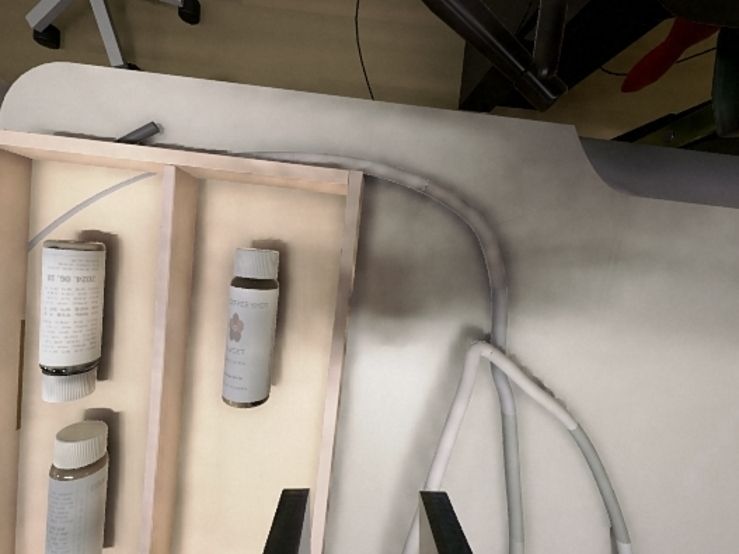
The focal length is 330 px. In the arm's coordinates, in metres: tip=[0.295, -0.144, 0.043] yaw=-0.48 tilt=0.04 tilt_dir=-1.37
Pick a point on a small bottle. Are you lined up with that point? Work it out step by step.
Small bottle: at (62, 366)
Where the gripper would land: (351, 379)
Gap right in the picture ≈ -0.139 m
Gap up in the picture ≈ 0.019 m
Picture right, in the arm's axes = (cos(yaw), sin(yaw)) = (cos(-0.48), sin(-0.48)) = (0.887, -0.462)
Picture up, in the arm's axes = (-sin(yaw), cos(yaw)) = (0.462, 0.887)
Move = gap right × picture right + gap up × picture up = -0.139 × (0.887, -0.462) + 0.019 × (0.462, 0.887) = (-0.115, 0.081) m
New position = tip + move = (0.295, -0.144) + (-0.115, 0.081) = (0.180, -0.063) m
Length of the move = √((-0.115)² + 0.081²) = 0.141 m
Lined up (within 0.02 m)? 0.141 ≥ 0.02, so no
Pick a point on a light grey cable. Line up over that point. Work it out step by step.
Light grey cable: at (499, 278)
Where the gripper would land: (351, 379)
Gap right in the picture ≈ 0.081 m
Gap up in the picture ≈ 0.059 m
Picture right, in the arm's axes = (cos(yaw), sin(yaw)) = (cos(-0.48), sin(-0.48)) = (0.887, -0.462)
Picture up, in the arm's axes = (-sin(yaw), cos(yaw)) = (0.462, 0.887)
Move = gap right × picture right + gap up × picture up = 0.081 × (0.887, -0.462) + 0.059 × (0.462, 0.887) = (0.099, 0.015) m
New position = tip + move = (0.295, -0.144) + (0.099, 0.015) = (0.394, -0.129) m
Length of the move = √(0.099² + 0.015²) = 0.100 m
Already lined up (within 0.02 m)? 0.100 ≥ 0.02, so no
